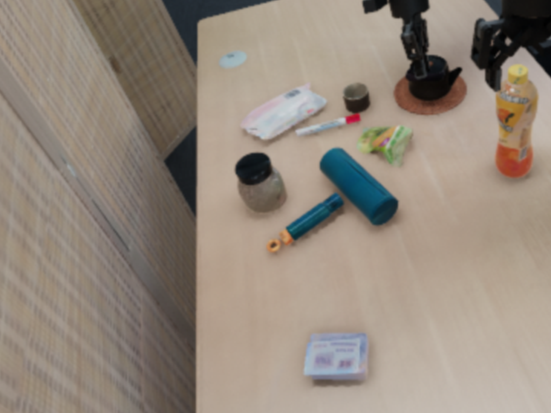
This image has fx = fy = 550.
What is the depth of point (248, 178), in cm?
98.4
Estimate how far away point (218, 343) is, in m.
0.86
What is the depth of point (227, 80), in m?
1.40
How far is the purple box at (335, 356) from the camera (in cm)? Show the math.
True span ~ 9.1 cm
Edges: (306, 356), (368, 356)
Apparent span = 368 - 306 = 62 px
Distance = focal length * true span / apparent span = 550 * 9.1 / 62 = 80.7 cm
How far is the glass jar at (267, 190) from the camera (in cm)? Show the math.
True span ~ 8.4 cm
Edges: (241, 200), (284, 185)
Apparent span = sqrt((284 - 241)**2 + (200 - 185)**2) = 46 px
Distance = focal length * true span / apparent span = 550 * 8.4 / 46 = 100.4 cm
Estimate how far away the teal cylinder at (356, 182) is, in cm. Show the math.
True span ~ 18.0 cm
Edges: (326, 152), (391, 218)
Apparent span = sqrt((391 - 326)**2 + (218 - 152)**2) = 93 px
Distance = focal length * true span / apparent span = 550 * 18.0 / 93 = 106.5 cm
